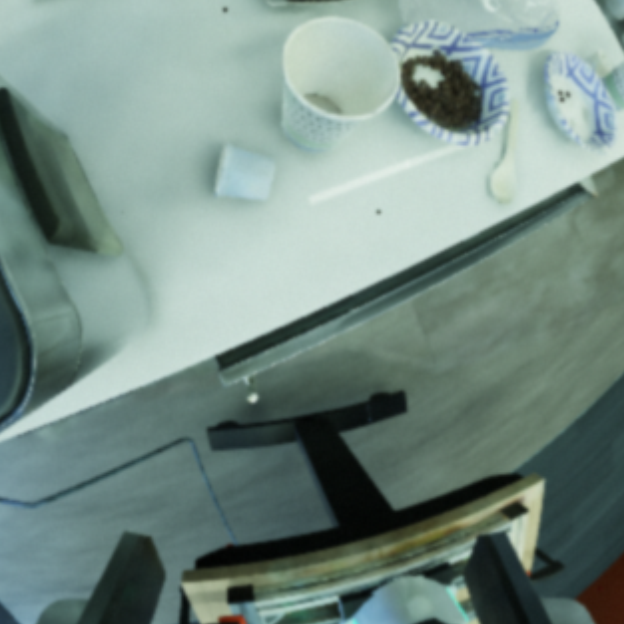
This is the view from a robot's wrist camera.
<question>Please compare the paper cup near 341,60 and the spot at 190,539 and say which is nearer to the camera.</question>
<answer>paper cup near 341,60</answer>
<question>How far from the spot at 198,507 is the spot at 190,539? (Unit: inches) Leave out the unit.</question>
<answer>6.2</answer>
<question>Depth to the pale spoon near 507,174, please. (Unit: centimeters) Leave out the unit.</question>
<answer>38.0</answer>
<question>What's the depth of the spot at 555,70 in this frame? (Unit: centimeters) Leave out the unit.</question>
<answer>37.9</answer>
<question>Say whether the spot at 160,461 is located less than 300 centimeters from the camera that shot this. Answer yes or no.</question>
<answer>yes</answer>
